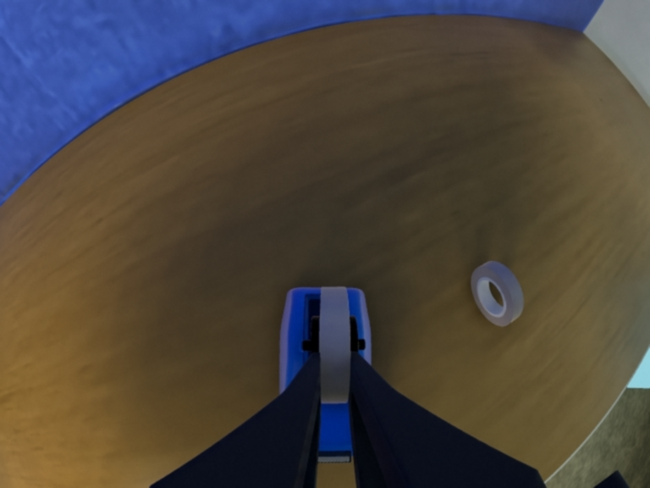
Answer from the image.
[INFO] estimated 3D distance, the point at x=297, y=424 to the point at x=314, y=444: 3.6 centimetres
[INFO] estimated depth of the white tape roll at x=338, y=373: 8.6 centimetres
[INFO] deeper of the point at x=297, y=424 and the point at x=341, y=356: The point at x=341, y=356
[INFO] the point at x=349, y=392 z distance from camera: 8.9 centimetres
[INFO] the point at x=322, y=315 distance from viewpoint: 9.4 centimetres
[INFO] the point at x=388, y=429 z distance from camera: 4.2 centimetres
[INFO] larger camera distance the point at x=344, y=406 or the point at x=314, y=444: The point at x=344, y=406
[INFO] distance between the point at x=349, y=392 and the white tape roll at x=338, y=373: 1.0 centimetres
